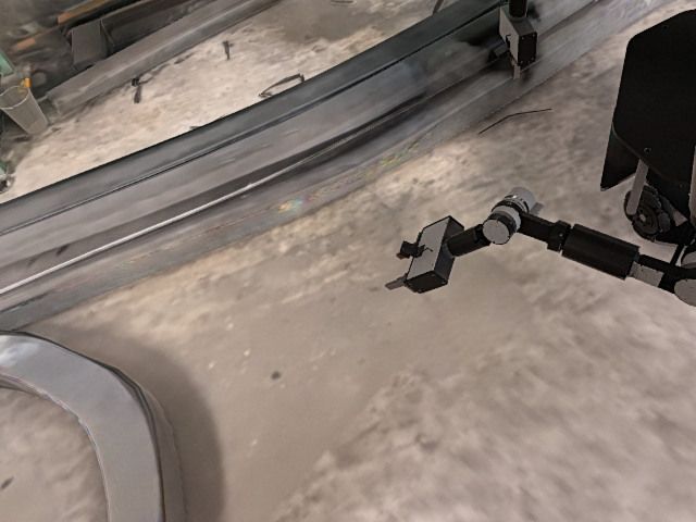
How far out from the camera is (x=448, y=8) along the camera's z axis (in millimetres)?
1801

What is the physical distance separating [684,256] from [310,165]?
3.193 ft

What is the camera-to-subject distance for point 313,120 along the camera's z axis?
5.436 ft

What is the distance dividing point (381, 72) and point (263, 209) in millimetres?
499

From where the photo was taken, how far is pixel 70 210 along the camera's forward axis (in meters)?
1.637

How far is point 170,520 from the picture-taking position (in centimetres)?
122.1

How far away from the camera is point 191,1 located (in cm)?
238.2

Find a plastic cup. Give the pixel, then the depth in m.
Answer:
(14, 102), 2.141 m

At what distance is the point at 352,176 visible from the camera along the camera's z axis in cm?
168.0

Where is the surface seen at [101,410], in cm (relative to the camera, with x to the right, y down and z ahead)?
(-54.1, 32.8, 136.0)

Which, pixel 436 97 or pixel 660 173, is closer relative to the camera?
pixel 660 173

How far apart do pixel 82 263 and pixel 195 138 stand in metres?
0.448

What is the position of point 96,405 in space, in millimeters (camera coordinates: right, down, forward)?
(-557, 319, 1371)

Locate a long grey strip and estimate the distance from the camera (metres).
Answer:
[67, 197], 1.661 metres

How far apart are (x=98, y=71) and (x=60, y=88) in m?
0.146

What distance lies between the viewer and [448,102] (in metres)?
1.707

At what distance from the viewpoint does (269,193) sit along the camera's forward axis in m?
1.653

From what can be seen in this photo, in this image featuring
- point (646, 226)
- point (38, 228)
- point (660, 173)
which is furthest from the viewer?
point (38, 228)
